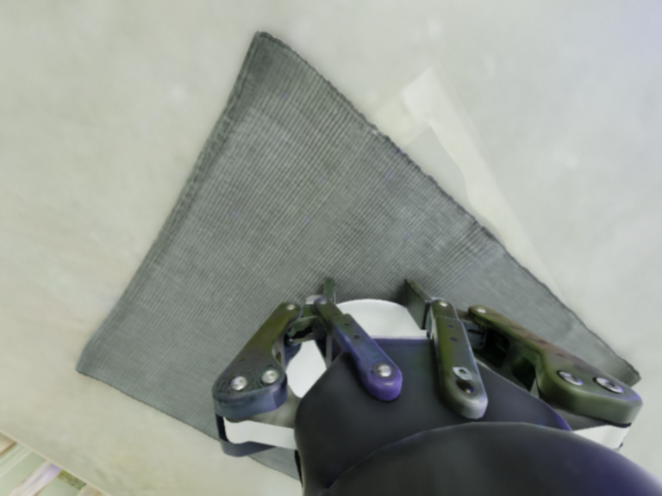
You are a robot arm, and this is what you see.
**Vertical offset of the spot at (x=266, y=486) w.r.t. gripper axis, tool frame.**
26.8 cm down.

**What's the camera's distance to the spot at (x=266, y=486)?**
About 24.1 cm.

**In which lateral direction, left or right, does the spot at (x=266, y=486) sit relative to the gripper?**
Left.

